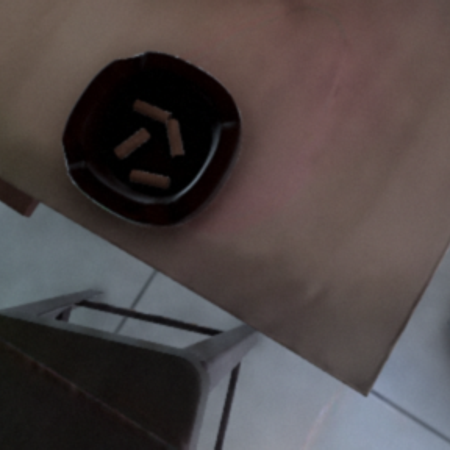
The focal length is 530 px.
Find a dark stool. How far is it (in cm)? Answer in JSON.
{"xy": [39, 371], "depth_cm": 60.5}
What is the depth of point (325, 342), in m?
0.319
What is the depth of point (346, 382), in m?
0.315
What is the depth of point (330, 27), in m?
0.350
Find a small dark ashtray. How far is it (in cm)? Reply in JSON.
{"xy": [169, 74], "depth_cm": 32.0}
